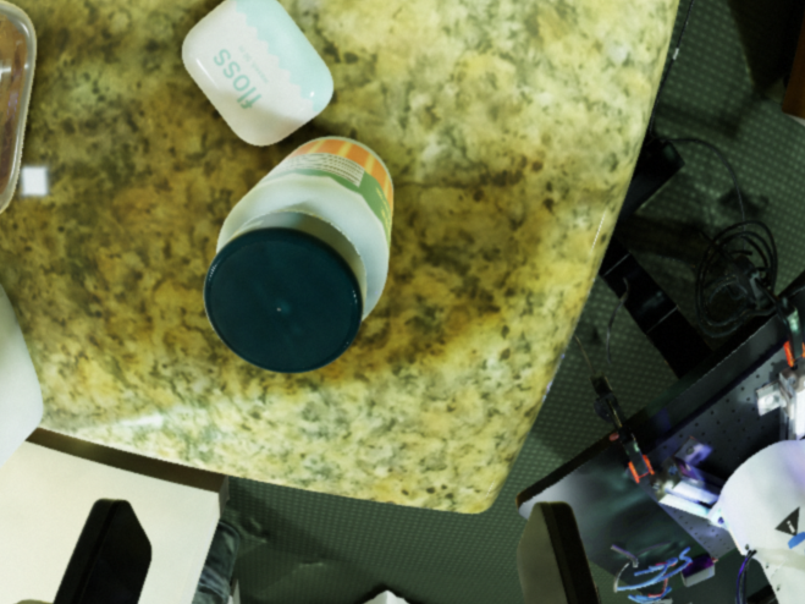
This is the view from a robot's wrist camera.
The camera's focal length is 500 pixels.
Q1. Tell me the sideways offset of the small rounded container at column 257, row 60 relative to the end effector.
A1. It's 3.2 cm left.

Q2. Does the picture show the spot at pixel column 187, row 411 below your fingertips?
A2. No.

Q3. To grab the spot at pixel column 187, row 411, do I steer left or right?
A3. It's left for the spot at pixel column 187, row 411.

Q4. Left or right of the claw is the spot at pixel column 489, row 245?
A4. Looks like right.

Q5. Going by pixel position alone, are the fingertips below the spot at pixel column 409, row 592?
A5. No.

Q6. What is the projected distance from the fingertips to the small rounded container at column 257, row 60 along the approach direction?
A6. Roughly 11.7 cm.

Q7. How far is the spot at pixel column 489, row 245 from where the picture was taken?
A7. Somewhere near 21.5 cm.

